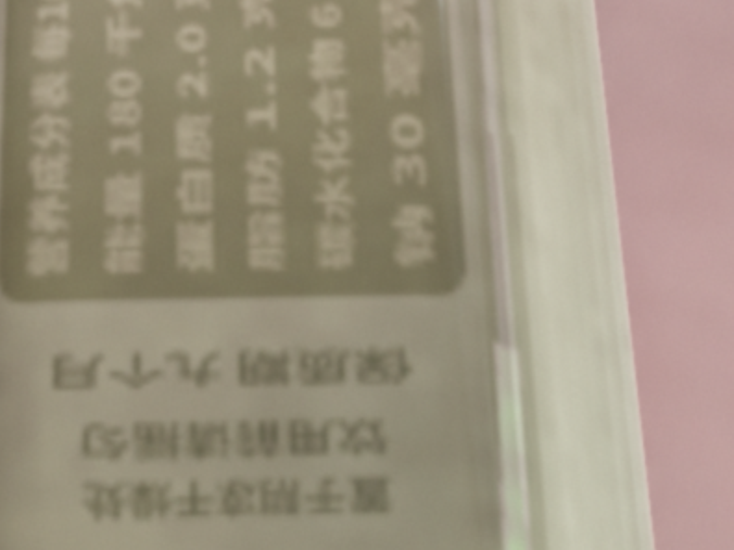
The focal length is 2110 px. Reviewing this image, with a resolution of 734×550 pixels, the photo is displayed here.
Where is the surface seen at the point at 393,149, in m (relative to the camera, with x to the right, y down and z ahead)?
(0.002, -0.009, 0.144)

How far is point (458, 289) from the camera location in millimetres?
140

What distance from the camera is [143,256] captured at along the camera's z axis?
140 millimetres

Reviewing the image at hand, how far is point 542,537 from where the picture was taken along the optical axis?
0.135 meters

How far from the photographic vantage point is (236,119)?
0.475ft

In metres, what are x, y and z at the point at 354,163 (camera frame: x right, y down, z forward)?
(-0.001, -0.008, 0.144)

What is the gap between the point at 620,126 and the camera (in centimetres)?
23.1

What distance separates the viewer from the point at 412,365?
0.449 feet

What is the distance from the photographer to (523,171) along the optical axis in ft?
0.489

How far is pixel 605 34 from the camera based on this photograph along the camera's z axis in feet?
0.776

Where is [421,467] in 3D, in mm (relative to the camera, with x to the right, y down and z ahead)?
(3, 12, 134)

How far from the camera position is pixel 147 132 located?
0.144 meters
